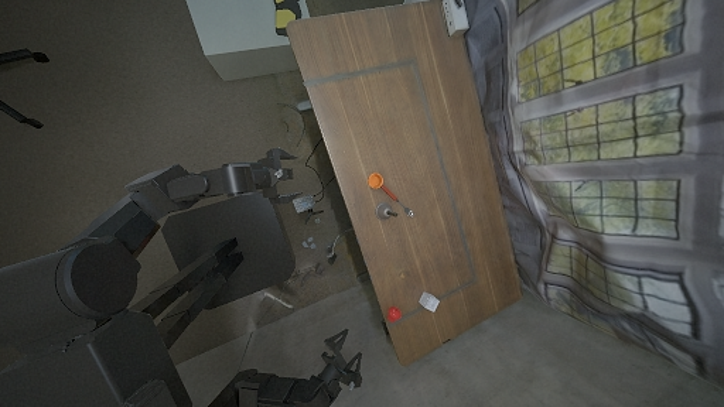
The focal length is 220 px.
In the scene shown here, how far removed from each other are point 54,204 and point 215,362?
134.9cm

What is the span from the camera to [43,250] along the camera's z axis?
1316 mm

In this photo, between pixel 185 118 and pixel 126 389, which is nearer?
pixel 126 389

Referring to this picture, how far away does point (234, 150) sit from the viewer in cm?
154.5

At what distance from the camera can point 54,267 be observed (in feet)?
0.99

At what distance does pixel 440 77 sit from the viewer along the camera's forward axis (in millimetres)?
964

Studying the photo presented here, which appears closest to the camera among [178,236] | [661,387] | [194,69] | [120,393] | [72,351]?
[72,351]

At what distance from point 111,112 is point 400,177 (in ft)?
5.89

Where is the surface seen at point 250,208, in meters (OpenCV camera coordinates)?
(-0.682, 0.030, 1.370)

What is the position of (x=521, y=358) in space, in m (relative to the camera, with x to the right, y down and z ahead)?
(0.644, 0.627, 0.902)

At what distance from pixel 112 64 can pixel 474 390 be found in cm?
251.8

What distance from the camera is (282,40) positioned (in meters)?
1.30

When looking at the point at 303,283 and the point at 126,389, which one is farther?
the point at 303,283

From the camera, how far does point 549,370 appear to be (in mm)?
829

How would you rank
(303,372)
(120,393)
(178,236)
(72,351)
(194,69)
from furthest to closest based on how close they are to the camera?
(194,69)
(178,236)
(303,372)
(120,393)
(72,351)

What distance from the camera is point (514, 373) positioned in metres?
0.85

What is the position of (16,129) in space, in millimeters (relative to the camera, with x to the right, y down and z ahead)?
(-1939, -416, 1250)

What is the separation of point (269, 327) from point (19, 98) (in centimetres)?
198.2

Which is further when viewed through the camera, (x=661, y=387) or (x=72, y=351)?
(x=661, y=387)

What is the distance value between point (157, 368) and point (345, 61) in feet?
3.28

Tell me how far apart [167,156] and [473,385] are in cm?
205.3

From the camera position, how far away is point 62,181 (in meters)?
1.32

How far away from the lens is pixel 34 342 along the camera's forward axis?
0.31m
